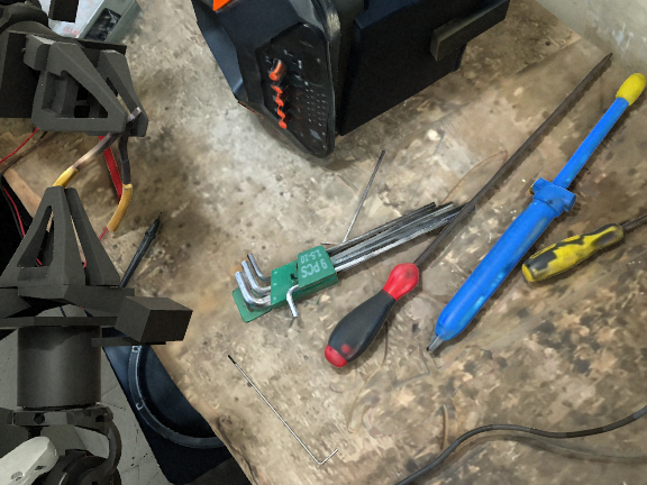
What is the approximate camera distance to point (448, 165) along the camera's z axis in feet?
2.50

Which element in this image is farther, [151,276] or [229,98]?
[229,98]

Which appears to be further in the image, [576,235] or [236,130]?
[236,130]

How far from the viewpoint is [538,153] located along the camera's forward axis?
0.75 metres

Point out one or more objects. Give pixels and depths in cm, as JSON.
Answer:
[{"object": "blue solder sucker", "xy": [446, 327], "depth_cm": 68.3}, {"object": "dark power cord", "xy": [549, 435], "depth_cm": 62.5}]

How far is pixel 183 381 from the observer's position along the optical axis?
72.3 cm

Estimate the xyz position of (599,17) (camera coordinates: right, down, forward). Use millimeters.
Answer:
(267, -219, 749)

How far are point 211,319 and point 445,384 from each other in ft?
0.75

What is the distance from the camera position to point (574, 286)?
0.70 metres

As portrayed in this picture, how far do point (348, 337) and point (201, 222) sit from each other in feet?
0.66

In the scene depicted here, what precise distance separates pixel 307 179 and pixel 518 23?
278 millimetres

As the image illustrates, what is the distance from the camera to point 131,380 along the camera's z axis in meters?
1.02

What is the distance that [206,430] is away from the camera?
39.35 inches

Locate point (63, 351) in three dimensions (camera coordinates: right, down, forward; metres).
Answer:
(-0.176, 0.074, 0.521)

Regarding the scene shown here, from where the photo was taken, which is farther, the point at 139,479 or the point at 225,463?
the point at 139,479

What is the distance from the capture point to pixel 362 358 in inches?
27.83

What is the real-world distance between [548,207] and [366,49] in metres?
0.23

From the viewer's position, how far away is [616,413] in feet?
2.18
